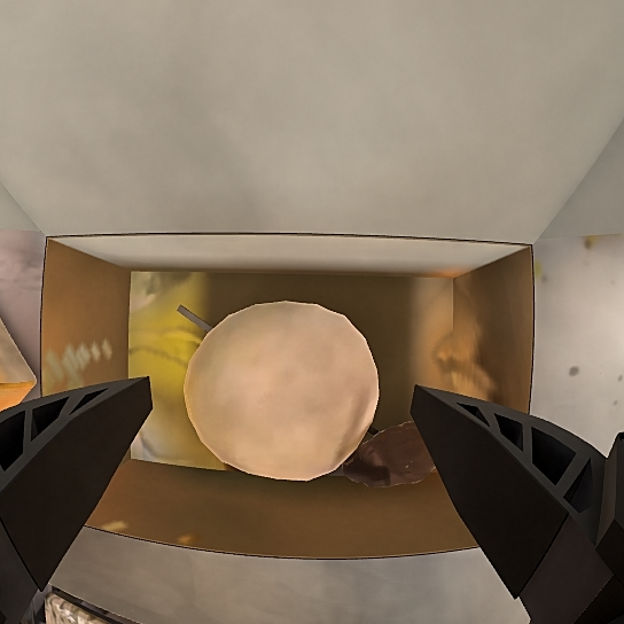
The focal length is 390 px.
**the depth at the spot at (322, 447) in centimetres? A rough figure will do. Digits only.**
12

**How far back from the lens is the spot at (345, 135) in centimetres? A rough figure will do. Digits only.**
8

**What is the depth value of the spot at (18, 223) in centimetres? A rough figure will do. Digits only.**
10

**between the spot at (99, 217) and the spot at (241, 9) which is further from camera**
spot at (99, 217)

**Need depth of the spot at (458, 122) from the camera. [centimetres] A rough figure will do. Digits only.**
7

